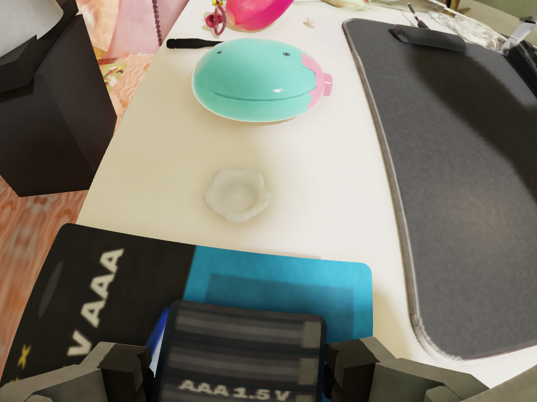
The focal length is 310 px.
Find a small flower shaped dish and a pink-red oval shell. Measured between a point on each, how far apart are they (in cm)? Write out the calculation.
Small flower shaped dish: pixel (251, 195), depth ≈ 14.5 cm
Pink-red oval shell: pixel (242, 4), depth ≈ 22.9 cm
Gap across the image ≈ 15.3 cm
Depth gap = 22.9 − 14.5 = 8.4 cm
Distance = √(gap across the image² + depth gap²) = √(15.3² + 8.4²) = 17.5 cm
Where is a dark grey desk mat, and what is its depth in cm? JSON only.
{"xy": [490, 130], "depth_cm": 17.6}
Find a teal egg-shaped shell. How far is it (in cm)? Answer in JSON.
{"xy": [280, 71], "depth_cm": 16.0}
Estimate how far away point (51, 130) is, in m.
0.294
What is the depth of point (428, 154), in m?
0.162
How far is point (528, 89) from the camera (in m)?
0.216
